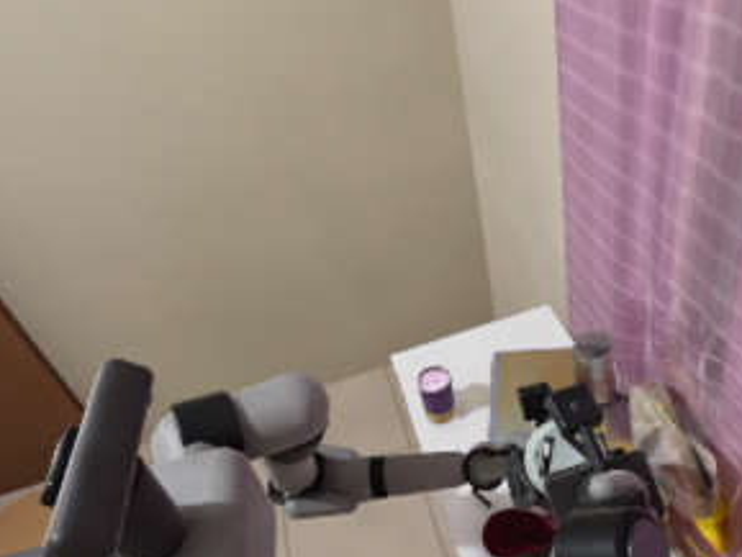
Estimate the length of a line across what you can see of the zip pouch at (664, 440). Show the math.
True span ≈ 20.9 cm
Edges: (629, 389), (713, 511)
Span in pixels = √((713 - 629)² + (511 - 389)²) = 148 px
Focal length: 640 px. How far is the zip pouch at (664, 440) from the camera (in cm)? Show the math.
Depth = focal length × true span / span in pixels = 640 × 20.9 / 148 = 90.4 cm
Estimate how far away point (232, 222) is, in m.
1.936
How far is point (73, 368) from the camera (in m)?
2.100
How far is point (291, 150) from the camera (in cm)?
185.0
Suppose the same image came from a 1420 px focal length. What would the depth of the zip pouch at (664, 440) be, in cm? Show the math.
Depth = focal length × true span / span in pixels = 1420 × 20.9 / 148 = 200.5 cm
